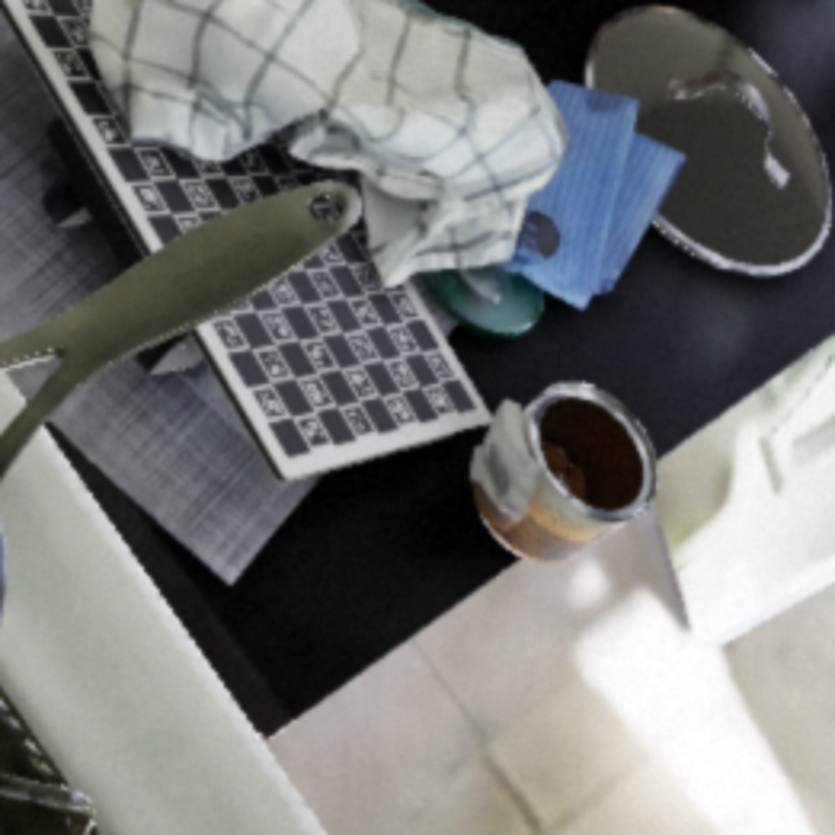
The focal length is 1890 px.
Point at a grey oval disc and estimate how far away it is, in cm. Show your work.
Pixel: (683, 59)
Edges: (648, 7), (779, 275)
Apparent size = sqrt((779 - 648)^2 + (275 - 7)^2) = 298 px
True size ≈ 20.9 cm
Distance from the camera = focal length * true size / apparent size = 1890 * 20.9 / 298 = 132.6 cm
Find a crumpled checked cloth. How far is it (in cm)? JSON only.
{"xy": [436, 203], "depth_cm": 107.5}
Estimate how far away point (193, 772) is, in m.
0.698
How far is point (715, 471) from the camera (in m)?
2.077
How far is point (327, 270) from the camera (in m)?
1.026
